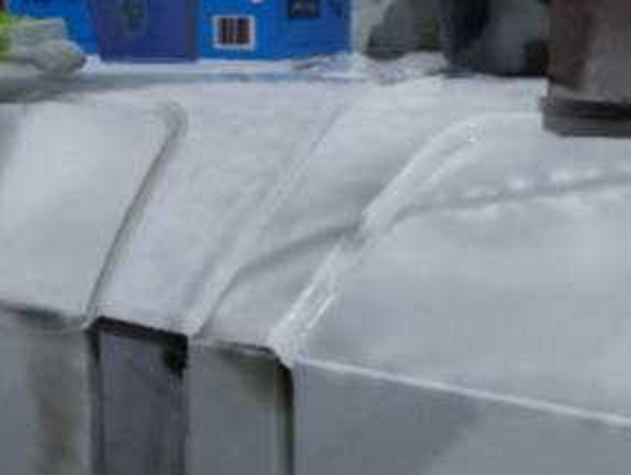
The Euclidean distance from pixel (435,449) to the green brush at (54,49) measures 13.2 inches.
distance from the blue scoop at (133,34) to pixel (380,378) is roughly 16.2 inches
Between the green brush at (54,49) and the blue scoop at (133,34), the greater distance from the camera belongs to the blue scoop.
